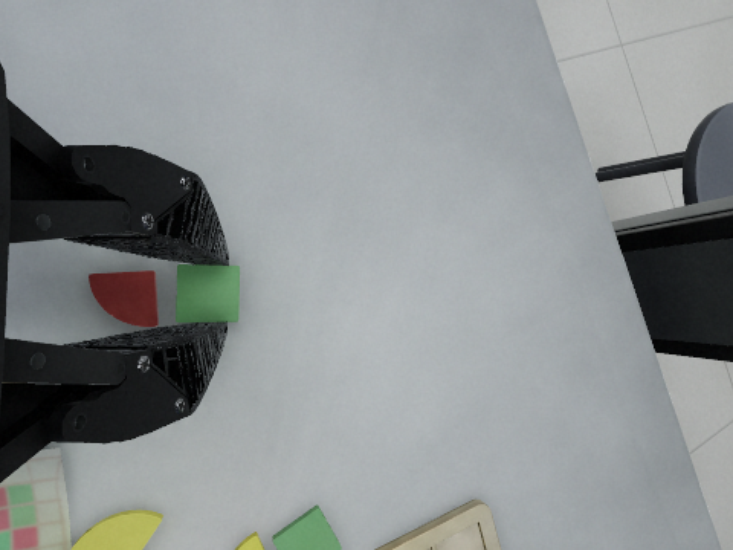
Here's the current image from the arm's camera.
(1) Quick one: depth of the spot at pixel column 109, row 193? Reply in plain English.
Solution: Looking through the camera, the spot at pixel column 109, row 193 is about 0.116 meters away.
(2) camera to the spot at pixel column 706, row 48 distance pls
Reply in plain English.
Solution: The camera is separated from the spot at pixel column 706, row 48 by 1.334 meters.
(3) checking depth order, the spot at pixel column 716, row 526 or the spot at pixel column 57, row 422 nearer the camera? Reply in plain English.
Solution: Between the spot at pixel column 716, row 526 and the spot at pixel column 57, row 422, the one closer to the camera is the spot at pixel column 57, row 422.
